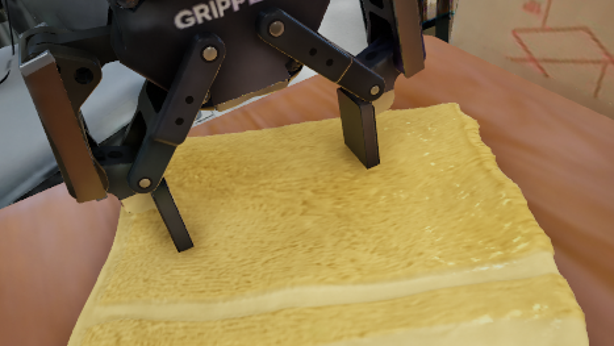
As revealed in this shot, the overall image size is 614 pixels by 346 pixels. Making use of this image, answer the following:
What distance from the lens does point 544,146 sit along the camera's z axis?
276 millimetres

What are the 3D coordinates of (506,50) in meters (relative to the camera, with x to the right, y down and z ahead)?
(0.137, -0.084, 0.370)

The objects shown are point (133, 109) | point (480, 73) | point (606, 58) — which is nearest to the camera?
point (606, 58)

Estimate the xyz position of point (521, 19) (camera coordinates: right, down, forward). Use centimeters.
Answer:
(14.0, -10.1, 35.2)

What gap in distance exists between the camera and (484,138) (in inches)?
11.37

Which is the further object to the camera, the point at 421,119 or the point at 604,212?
the point at 421,119

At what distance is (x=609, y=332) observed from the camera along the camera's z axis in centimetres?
19.4

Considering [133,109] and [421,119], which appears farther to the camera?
[133,109]

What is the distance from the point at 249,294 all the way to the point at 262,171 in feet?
0.224

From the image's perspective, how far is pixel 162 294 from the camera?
21.4 cm

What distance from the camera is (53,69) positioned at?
0.166m

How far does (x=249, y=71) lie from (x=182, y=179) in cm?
8.2

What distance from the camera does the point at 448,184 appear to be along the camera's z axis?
23.6cm

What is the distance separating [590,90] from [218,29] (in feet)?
0.788

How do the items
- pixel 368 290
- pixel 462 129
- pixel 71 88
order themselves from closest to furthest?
pixel 71 88 → pixel 368 290 → pixel 462 129

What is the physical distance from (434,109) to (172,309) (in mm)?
166

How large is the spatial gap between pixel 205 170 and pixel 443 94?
0.512 feet

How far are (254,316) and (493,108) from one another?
0.190 meters

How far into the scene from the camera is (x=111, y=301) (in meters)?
0.215

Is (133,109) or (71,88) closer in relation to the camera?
(71,88)

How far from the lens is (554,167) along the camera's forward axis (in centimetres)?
26.3

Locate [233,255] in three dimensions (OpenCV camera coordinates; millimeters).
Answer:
(-31, 35, 226)

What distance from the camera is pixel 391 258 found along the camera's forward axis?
20.9 cm
